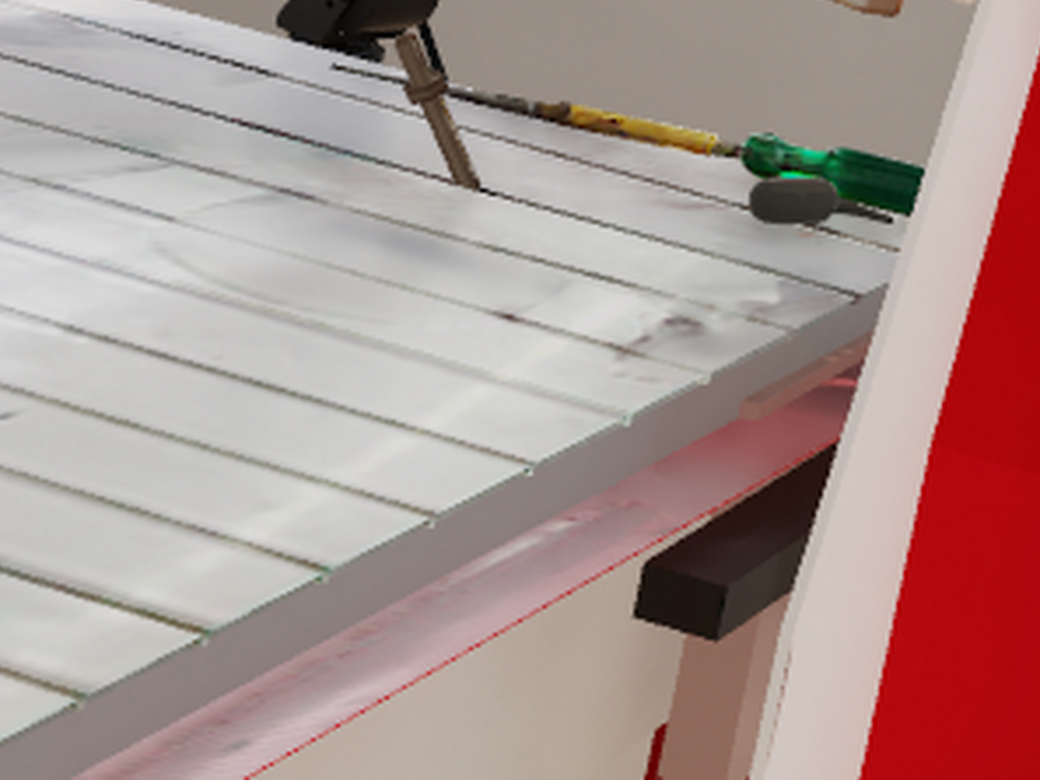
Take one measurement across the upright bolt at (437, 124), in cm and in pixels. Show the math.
Physical size ≈ 8.9 cm
Opposite edges: (407, 32), (458, 184)
Size in the image = √((458 − 407)² + (184 − 32)²) = 160 px
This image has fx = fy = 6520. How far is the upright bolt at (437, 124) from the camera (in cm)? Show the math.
Depth = focal length × physical size / size in the image = 6520 × 8.9 / 160 = 362.7 cm
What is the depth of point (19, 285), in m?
3.081
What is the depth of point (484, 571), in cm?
290.0
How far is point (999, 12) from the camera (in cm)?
312.9
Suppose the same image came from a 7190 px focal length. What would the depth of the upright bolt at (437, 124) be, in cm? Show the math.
Depth = focal length × physical size / size in the image = 7190 × 8.9 / 160 = 399.9 cm
